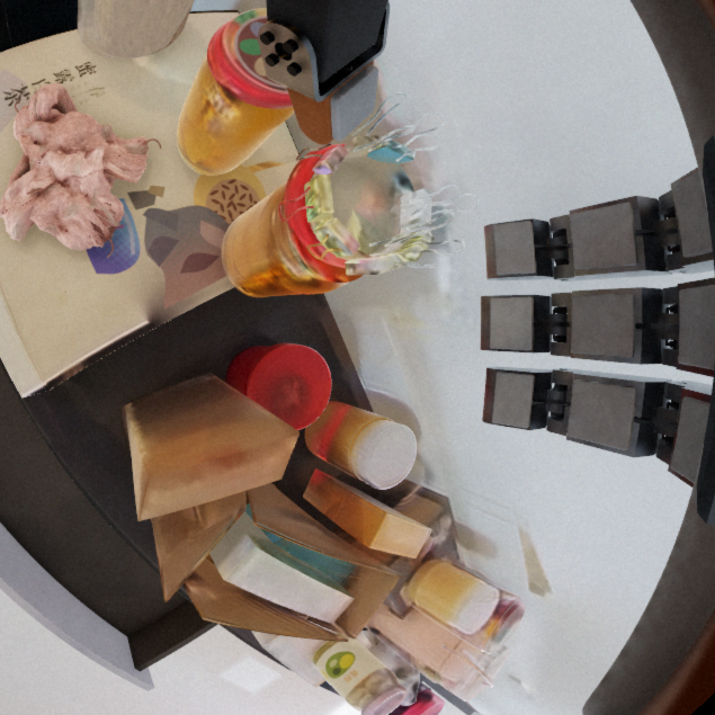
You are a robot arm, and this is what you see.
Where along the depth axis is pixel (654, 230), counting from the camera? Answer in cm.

approximately 10.3 centimeters

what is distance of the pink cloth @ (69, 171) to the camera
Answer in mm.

approximately 160 millimeters

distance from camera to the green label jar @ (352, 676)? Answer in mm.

approximately 310 millimeters

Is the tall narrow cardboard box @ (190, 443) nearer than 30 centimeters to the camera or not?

yes

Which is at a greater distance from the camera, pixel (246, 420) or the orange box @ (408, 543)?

the orange box @ (408, 543)

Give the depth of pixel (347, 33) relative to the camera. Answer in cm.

approximately 6.5 centimeters

